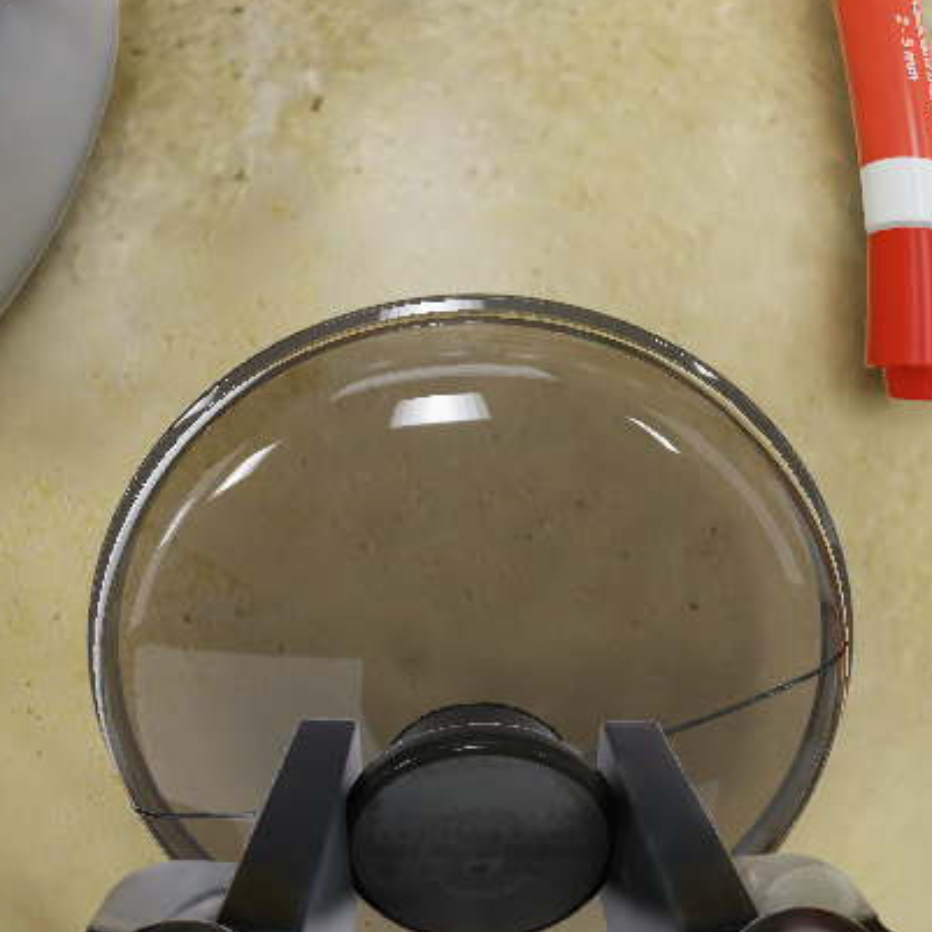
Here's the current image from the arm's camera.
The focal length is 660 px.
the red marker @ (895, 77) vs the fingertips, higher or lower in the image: higher
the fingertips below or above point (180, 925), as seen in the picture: above
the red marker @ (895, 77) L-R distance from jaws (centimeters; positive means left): -7
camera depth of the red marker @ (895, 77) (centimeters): 8
